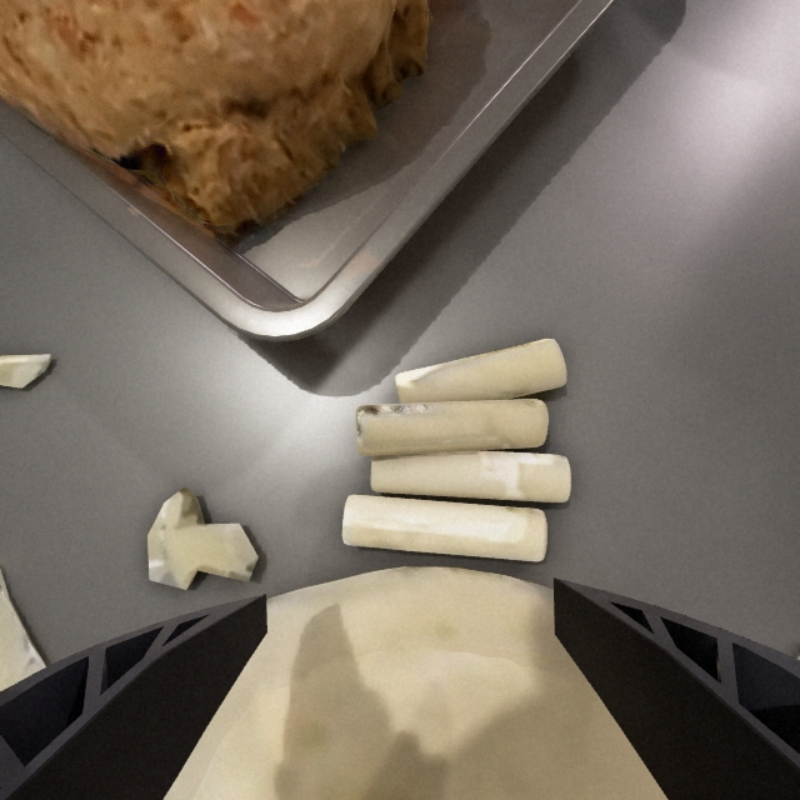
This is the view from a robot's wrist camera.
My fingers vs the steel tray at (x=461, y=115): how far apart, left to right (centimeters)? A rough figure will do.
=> For the steel tray at (x=461, y=115): 3 centimeters to the right.
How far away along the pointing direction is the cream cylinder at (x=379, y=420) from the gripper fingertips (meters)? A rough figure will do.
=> That'd be 0.04 meters.
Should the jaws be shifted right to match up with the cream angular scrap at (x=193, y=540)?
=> nope
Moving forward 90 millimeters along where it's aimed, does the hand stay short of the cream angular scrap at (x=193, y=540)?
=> nope
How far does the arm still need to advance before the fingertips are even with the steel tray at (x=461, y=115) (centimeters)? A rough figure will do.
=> Estimated 10 centimeters.
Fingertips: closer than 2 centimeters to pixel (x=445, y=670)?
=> nope
